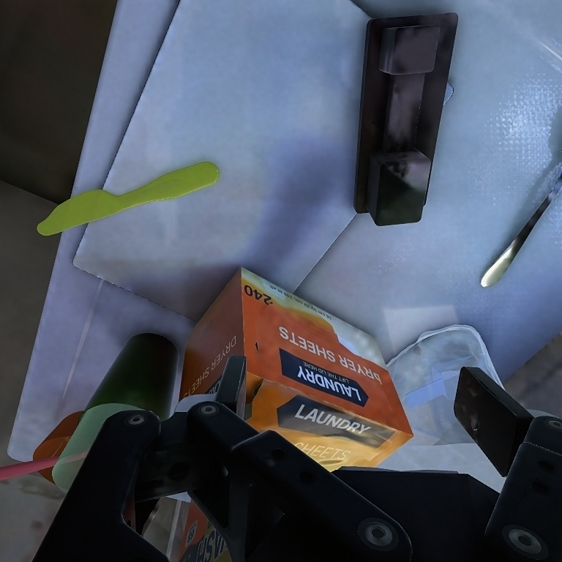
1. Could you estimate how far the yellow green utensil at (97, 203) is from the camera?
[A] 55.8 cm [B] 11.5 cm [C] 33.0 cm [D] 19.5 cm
C
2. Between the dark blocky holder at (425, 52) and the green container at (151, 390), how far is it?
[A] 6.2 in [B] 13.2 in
B
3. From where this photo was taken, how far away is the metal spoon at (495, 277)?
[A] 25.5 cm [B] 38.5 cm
B
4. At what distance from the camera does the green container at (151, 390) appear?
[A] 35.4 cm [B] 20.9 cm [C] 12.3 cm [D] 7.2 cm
A
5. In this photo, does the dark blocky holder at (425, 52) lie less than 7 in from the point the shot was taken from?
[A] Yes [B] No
B
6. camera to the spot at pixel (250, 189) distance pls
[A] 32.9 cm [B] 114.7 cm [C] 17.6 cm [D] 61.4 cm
A
